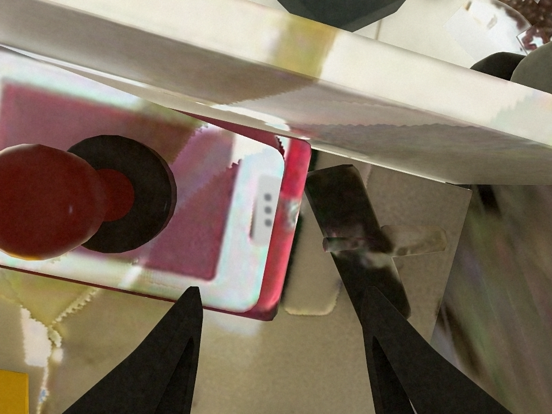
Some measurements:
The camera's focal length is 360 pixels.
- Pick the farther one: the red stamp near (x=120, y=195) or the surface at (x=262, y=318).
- the surface at (x=262, y=318)
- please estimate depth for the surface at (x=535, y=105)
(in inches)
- 3.7in
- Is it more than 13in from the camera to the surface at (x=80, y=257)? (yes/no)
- no
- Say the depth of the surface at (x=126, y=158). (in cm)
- 13.0cm
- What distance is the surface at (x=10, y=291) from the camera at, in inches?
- 6.9in
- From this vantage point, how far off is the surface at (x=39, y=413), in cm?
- 18.0cm
